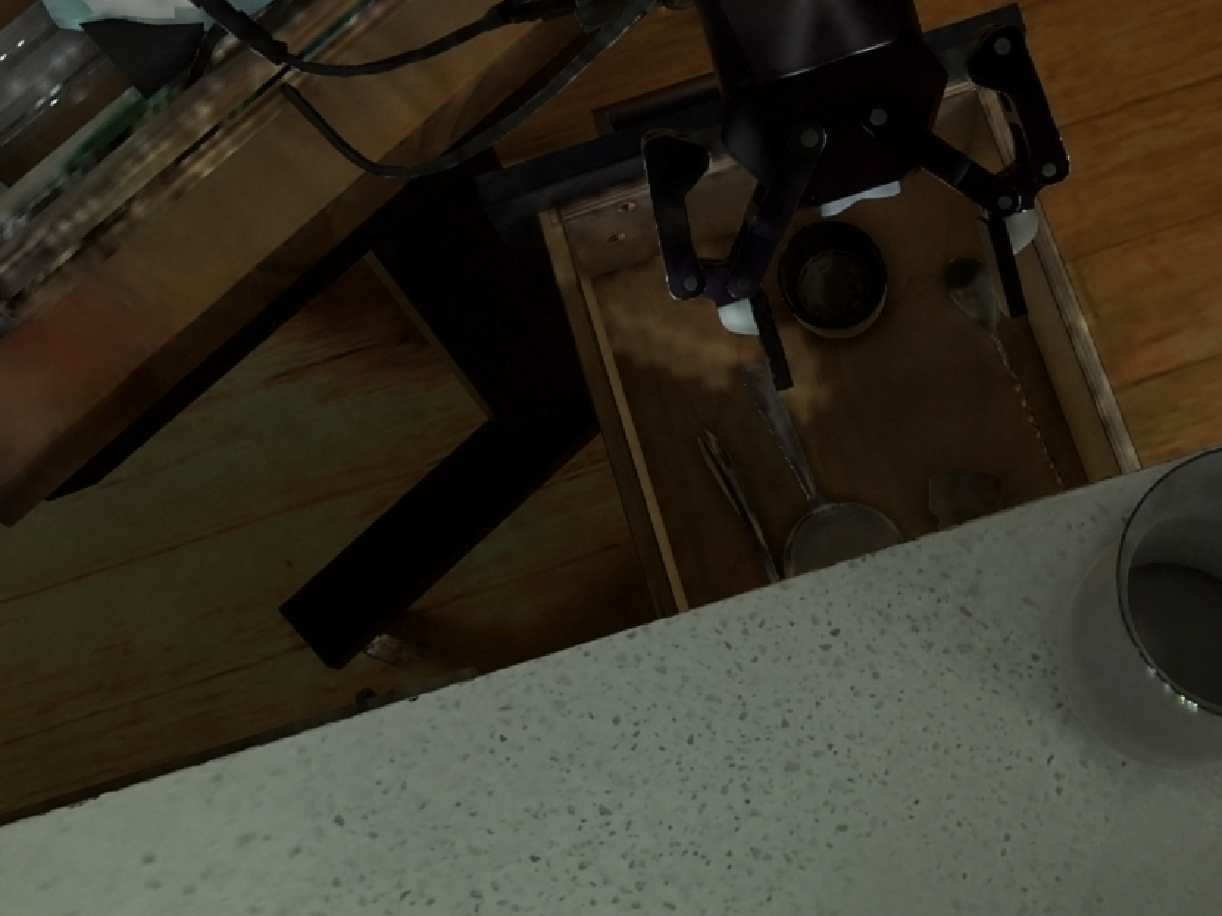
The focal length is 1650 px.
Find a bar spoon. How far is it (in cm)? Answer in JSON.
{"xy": [977, 297], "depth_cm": 97.9}
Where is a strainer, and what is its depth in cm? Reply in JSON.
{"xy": [730, 474], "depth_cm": 95.5}
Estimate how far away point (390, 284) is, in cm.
111.8
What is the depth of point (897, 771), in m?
0.618
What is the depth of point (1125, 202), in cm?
163.2
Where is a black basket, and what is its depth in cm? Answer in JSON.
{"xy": [840, 237], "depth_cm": 98.4}
